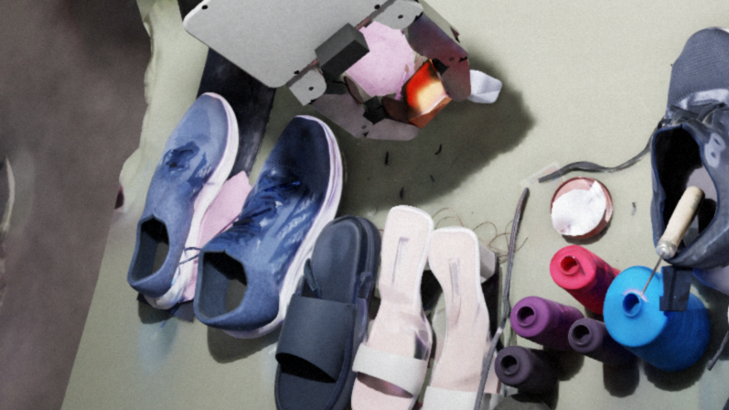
Actual length of the blue sneaker at column 172, row 185, please. In meters, please. Answer in JSON.
Answer: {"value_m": 0.26}
the blue sneaker at column 172, row 185 how wide
In meters, please. Answer in JSON.
Answer: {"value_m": 0.07}
Which of the two, the blue sneakers at column 310, row 192 or the awl, is further from the camera? Answer in JSON.
Answer: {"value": "blue sneakers"}
